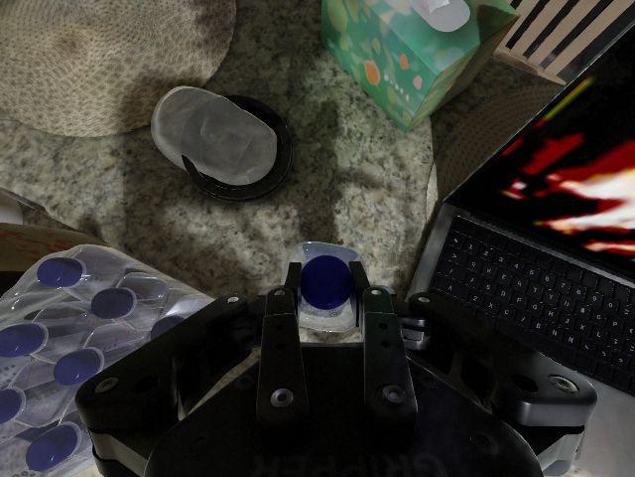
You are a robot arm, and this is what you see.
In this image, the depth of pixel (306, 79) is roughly 14.8 inches.
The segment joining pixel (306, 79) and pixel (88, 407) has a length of 16.2 inches.
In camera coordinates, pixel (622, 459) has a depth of 11.0 inches.
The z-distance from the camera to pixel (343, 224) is 13.4 inches.
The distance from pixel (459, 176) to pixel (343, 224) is 6.5 inches.
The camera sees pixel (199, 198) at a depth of 13.6 inches.
